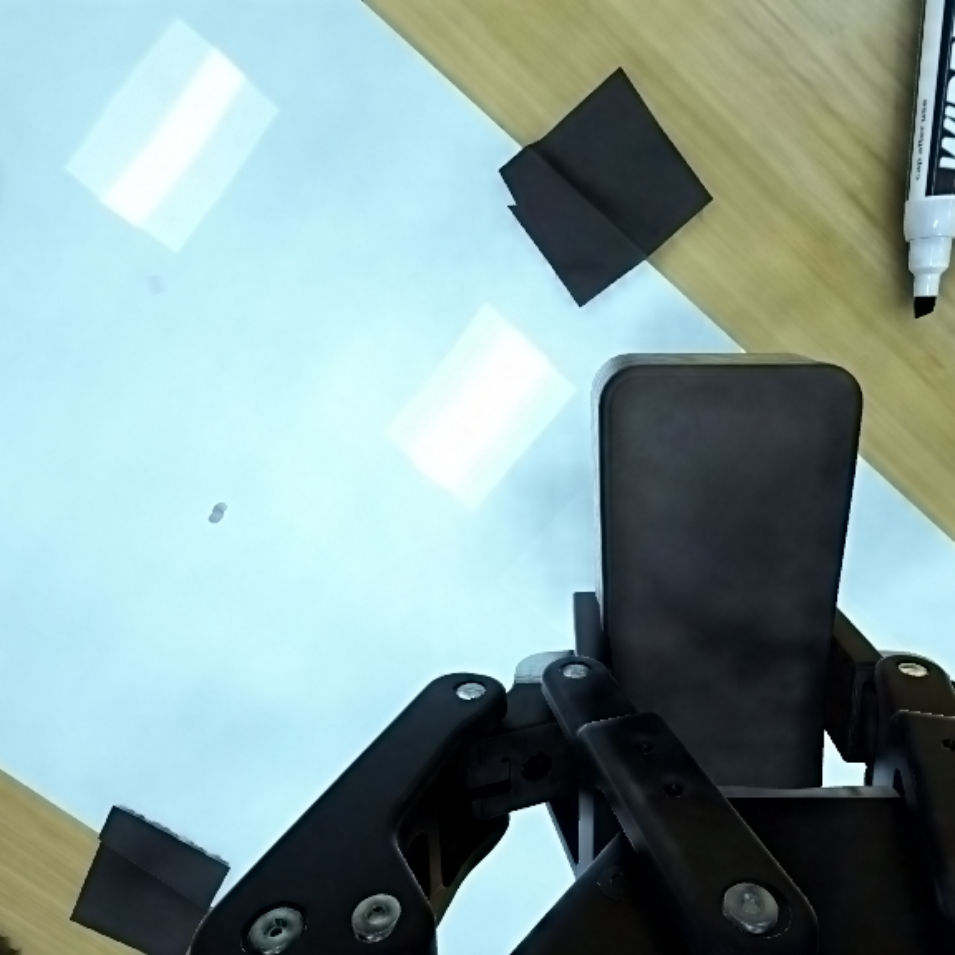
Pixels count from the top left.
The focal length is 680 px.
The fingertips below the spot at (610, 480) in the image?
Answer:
Yes.
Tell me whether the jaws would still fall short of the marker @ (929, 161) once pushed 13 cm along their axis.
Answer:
No.
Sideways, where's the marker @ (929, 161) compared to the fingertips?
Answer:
Lining my fingers up with the marker @ (929, 161) takes a sideways move of 7.4 cm to the right.
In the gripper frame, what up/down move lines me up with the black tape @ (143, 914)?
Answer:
For the arm to point straight at the black tape @ (143, 914), its up/down shift in the tool frame is 16.2 cm down.
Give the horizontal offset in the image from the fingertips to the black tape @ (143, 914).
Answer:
The lateral shift required before the jaws line up with the black tape @ (143, 914) is 20.6 cm to the left.
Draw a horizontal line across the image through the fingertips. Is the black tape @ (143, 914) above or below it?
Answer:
In the image, the black tape @ (143, 914) is below the fingertips.
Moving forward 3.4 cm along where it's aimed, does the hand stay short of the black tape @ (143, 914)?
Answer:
Yes.
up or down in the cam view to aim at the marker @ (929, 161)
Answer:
Aiming the end effector at the marker @ (929, 161) requires, in the camera image, a move up.
